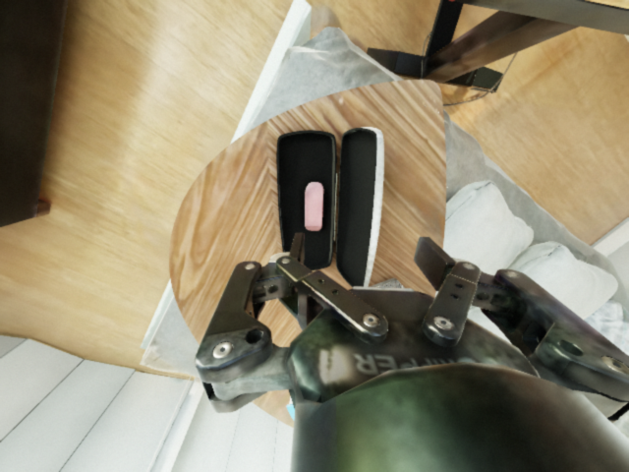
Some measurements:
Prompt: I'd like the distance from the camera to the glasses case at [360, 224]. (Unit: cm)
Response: Looks like 22.3cm.

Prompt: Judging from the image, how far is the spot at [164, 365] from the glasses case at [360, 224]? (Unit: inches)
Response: Just about 52.5in.

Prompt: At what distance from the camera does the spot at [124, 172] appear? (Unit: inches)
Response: Maybe 45.2in.

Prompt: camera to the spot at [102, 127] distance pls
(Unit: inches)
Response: The depth is 41.6in.

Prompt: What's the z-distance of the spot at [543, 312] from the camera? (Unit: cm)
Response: 8.6cm, roughly.

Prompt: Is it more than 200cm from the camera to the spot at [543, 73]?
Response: no

